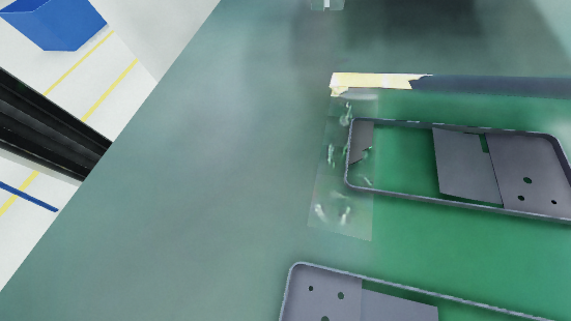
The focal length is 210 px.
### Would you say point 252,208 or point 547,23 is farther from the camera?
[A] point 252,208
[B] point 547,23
[B] point 547,23

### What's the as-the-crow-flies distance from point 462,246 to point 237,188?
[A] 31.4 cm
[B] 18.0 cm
[B] 18.0 cm

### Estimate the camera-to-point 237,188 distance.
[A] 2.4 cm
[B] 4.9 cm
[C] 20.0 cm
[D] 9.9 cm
[C] 20.0 cm

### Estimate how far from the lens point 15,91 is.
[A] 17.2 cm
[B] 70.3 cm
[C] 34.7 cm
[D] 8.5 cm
[C] 34.7 cm

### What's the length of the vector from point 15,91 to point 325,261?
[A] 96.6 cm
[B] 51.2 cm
[B] 51.2 cm

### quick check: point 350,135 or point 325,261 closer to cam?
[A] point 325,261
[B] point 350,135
[A] point 325,261

